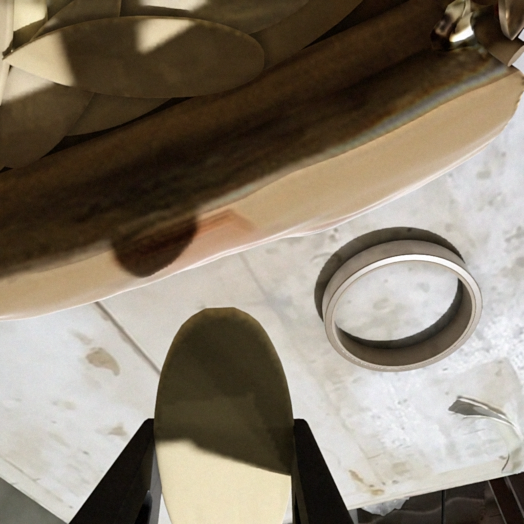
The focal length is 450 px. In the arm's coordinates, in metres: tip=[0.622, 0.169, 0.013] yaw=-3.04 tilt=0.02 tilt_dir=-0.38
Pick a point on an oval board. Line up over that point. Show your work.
Oval board: pixel (142, 53)
Spot straight below the gripper: (245, 244)
Gap right in the picture ≈ -0.045 m
Gap up in the picture ≈ 0.063 m
Picture right, in the arm's axes = (cos(yaw), sin(yaw)) = (cos(-3.04), sin(-3.04)) = (-0.995, -0.101)
Picture up, in the arm's axes = (-sin(yaw), cos(yaw)) = (0.101, -0.995)
Move = gap right × picture right + gap up × picture up = -0.045 × (-0.995, -0.101) + 0.063 × (0.101, -0.995) = (0.051, -0.058) m
New position = tip + move = (0.622, 0.169) + (0.051, -0.058) = (0.673, 0.111) m
Distance to move = √(0.051² + (-0.058)²) = 0.077 m
Lined up to begin with (within 0.02 m)? 0.077 ≥ 0.02, so no
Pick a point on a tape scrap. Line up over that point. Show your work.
Tape scrap: pixel (497, 425)
Spot straight below the gripper: (245, 244)
Gap right in the picture ≈ 0.192 m
Gap up in the picture ≈ -0.210 m
Picture right, in the arm's axes = (cos(yaw), sin(yaw)) = (cos(-3.04), sin(-3.04)) = (-0.995, -0.101)
Picture up, in the arm's axes = (-sin(yaw), cos(yaw)) = (0.101, -0.995)
Move = gap right × picture right + gap up × picture up = 0.192 × (-0.995, -0.101) + (-0.210) × (0.101, -0.995) = (-0.212, 0.190) m
New position = tip + move = (0.622, 0.169) + (-0.212, 0.190) = (0.410, 0.359) m
Distance to move = √((-0.212)² + 0.190²) = 0.285 m
Lined up to begin with (within 0.02 m)? 0.285 ≥ 0.02, so no
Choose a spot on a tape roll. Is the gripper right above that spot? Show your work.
Tape roll: pixel (346, 279)
Spot straight below the gripper: (245, 244)
Gap right in the picture ≈ 0.055 m
Gap up in the picture ≈ -0.061 m
Picture right, in the arm's axes = (cos(yaw), sin(yaw)) = (cos(-3.04), sin(-3.04)) = (-0.995, -0.101)
Picture up, in the arm's axes = (-sin(yaw), cos(yaw)) = (0.101, -0.995)
Move = gap right × picture right + gap up × picture up = 0.055 × (-0.995, -0.101) + (-0.061) × (0.101, -0.995) = (-0.061, 0.055) m
New position = tip + move = (0.622, 0.169) + (-0.061, 0.055) = (0.561, 0.224) m
Distance to move = √((-0.061)² + 0.055²) = 0.082 m
Lined up (within 0.02 m)? 0.082 ≥ 0.02, so no
